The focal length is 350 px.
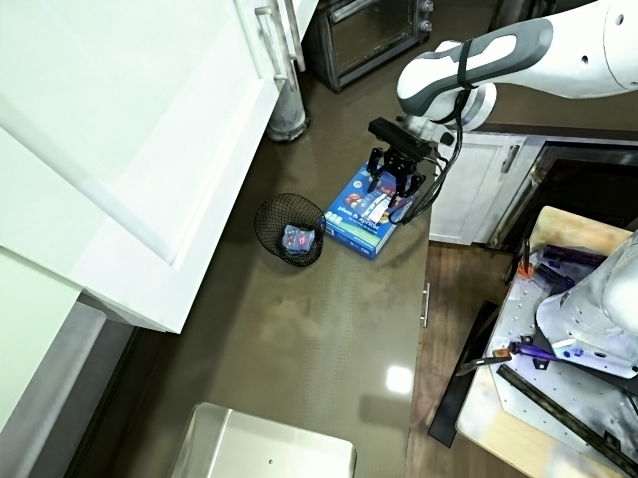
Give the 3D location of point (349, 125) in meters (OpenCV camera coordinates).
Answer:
(0.100, -0.378, 1.164)

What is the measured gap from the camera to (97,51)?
0.28 metres

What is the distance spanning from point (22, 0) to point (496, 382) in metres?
0.99

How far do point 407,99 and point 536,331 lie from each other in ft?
2.19

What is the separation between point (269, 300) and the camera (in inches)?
35.55

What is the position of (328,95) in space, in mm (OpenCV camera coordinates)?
(35, -512, 1250)

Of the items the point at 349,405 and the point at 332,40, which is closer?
the point at 349,405

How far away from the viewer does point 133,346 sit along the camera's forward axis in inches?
31.23

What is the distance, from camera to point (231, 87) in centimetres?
47.7

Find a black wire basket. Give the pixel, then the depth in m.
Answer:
(288, 258), 0.870 m

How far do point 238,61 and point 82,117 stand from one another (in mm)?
271

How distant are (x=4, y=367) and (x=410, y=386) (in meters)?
0.70

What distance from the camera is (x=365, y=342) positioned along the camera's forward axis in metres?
0.82

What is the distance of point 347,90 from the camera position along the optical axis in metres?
1.25

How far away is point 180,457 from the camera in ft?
2.59

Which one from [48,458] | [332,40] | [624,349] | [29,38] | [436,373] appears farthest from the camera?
[436,373]

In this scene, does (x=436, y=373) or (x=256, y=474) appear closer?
(x=256, y=474)

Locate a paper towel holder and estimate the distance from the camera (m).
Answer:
(284, 138), 1.158 m

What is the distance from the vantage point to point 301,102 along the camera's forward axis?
1.12 m
